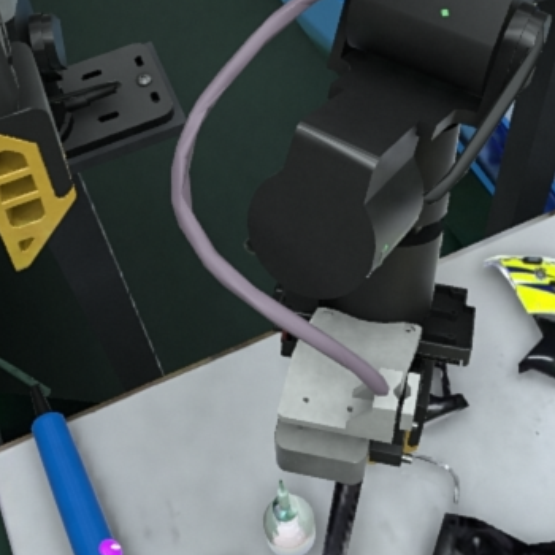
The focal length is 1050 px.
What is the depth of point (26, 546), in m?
0.60
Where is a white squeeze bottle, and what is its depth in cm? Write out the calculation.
Location: (298, 527)
Endpoints: (263, 526), (315, 526)
Span in the image = 315 − 263 = 52 px
True span ≈ 2.8 cm
Distance from the camera = focal length × true span ÷ span in the image = 1050 × 2.8 ÷ 52 = 56.5 cm
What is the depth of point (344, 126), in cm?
41.4
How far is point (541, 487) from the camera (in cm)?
60.8
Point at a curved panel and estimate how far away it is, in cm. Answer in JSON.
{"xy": [539, 294], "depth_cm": 65.8}
